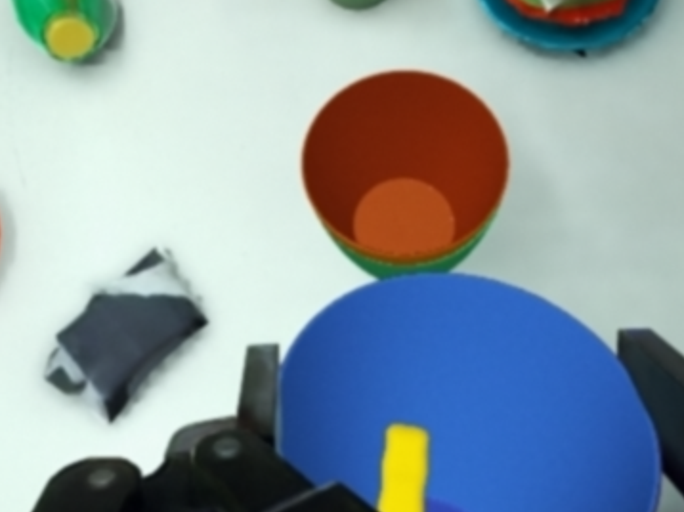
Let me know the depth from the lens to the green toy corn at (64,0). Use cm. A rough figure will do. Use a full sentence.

From the lens, the green toy corn at (64,0) is about 37 cm away.

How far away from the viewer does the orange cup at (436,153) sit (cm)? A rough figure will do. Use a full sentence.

Judging by eye, the orange cup at (436,153) is 32 cm from the camera.

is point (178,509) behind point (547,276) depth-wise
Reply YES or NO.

NO.

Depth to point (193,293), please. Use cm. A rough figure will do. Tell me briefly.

The photo places point (193,293) at a depth of 36 cm.

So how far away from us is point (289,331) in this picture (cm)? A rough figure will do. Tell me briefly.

The distance between the lens and point (289,331) is 35 cm.

